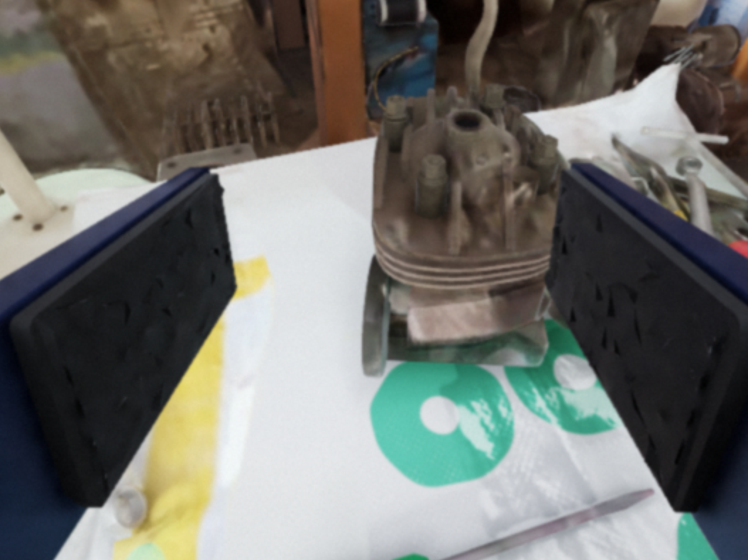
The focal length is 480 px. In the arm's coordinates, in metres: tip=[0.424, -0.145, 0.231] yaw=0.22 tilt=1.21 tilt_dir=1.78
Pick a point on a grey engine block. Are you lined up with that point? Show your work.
Grey engine block: pixel (435, 156)
Where the gripper would land, going straight down: (388, 546)
Gap right in the picture ≈ 0.021 m
Gap up in the picture ≈ 0.122 m
Picture right, in the arm's axes = (cos(yaw), sin(yaw)) = (cos(0.22), sin(0.22)) = (0.976, 0.218)
Picture up, in the arm's axes = (-sin(yaw), cos(yaw)) = (-0.218, 0.976)
Move = gap right × picture right + gap up × picture up = 0.021 × (0.976, 0.218) + 0.122 × (-0.218, 0.976) = (-0.006, 0.124) m
New position = tip + move = (0.424, -0.145) + (-0.006, 0.124) = (0.418, -0.021) m
Distance to move = √((-0.006)² + 0.124²) = 0.124 m
Lined up (within 0.02 m)? 0.124 ≥ 0.02, so no
